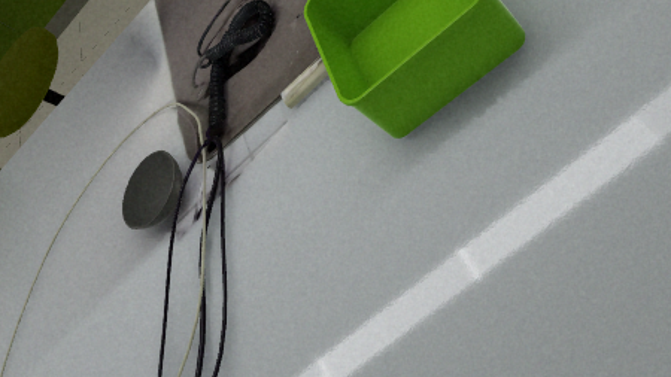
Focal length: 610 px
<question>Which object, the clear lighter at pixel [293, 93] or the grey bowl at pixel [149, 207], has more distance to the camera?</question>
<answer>The grey bowl.</answer>
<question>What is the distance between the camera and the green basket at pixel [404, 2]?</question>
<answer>531 millimetres.</answer>
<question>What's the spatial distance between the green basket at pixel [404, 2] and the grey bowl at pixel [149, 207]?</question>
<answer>358 millimetres.</answer>
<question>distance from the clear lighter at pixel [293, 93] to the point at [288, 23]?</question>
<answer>103 millimetres.</answer>
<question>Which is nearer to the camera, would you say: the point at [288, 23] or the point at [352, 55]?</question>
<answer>The point at [352, 55].</answer>
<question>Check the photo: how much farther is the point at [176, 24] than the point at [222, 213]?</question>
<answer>209 millimetres.</answer>
